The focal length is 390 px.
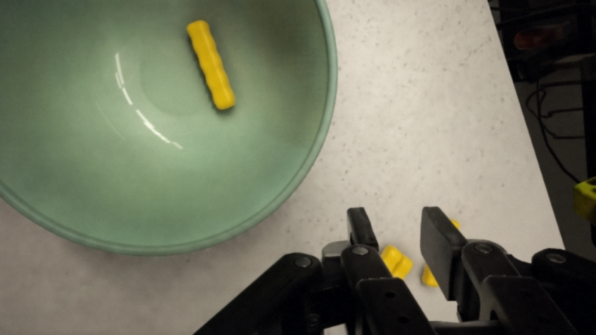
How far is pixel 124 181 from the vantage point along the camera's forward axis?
0.223 meters

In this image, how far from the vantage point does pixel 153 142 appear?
0.245 metres

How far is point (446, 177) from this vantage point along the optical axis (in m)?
0.290

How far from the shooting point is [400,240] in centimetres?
29.5

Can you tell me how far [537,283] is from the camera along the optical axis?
95mm

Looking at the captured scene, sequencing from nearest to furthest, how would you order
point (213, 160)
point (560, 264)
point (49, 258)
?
point (560, 264), point (213, 160), point (49, 258)

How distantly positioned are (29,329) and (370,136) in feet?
0.895

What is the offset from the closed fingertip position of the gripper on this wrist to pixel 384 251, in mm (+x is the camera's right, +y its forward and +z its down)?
(24, 123, 37)

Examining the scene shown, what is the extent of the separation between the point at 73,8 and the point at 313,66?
0.437 feet

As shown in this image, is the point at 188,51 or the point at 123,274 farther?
the point at 123,274

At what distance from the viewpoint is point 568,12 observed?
12.48 inches

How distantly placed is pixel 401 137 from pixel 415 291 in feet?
0.399

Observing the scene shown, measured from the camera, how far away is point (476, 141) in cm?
28.7

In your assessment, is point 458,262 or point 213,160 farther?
point 213,160

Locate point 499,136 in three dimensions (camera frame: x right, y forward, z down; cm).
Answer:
(14.8, 28.8, -2.3)

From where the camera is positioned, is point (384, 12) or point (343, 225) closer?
point (384, 12)

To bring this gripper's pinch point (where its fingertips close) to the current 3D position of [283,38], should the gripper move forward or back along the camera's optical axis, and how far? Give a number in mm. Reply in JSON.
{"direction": "forward", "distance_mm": 47}

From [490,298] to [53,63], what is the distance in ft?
0.756

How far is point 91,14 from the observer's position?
0.217 m

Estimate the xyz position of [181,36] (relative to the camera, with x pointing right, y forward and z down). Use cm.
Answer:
(-7.2, 24.1, -8.0)

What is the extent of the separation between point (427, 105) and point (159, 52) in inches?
7.16

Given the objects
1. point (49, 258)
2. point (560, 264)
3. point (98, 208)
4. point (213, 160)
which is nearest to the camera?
point (560, 264)

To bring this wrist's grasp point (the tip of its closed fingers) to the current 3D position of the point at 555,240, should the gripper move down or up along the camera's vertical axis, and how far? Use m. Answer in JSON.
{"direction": "down", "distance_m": 0.033}

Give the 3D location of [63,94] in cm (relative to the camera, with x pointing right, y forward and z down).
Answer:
(-13.0, 21.7, -4.0)

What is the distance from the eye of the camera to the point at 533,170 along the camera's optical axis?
0.297 meters

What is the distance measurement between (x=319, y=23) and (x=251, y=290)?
123 mm

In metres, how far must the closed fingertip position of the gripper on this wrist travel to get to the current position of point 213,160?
0.122
